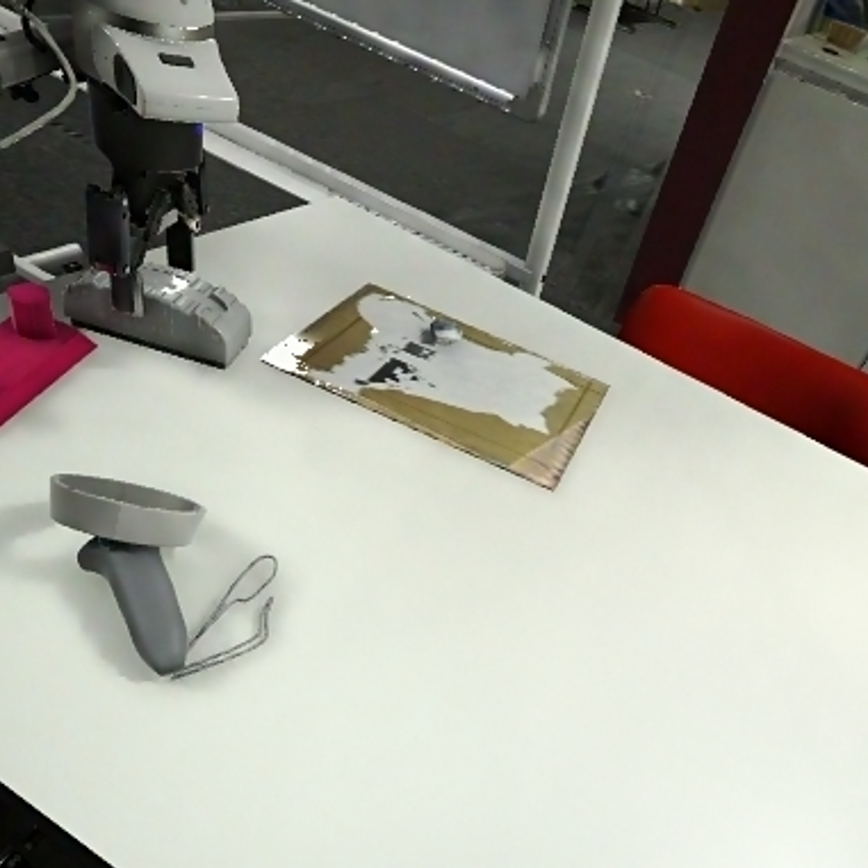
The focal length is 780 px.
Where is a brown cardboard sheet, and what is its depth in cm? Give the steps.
Position in the image: (472, 386)
Endpoints: (314, 319), (583, 439)
Apparent size = √((583 - 314)² + (439 - 319)²) = 295 px
Actual size ≈ 29.4 cm
Distance from the camera = focal length · actual size / apparent size = 780 · 29.4 / 295 = 77.7 cm
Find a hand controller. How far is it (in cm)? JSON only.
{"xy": [130, 520], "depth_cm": 46.4}
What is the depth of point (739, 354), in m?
1.058
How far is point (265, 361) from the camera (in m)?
0.709
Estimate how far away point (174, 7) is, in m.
0.508
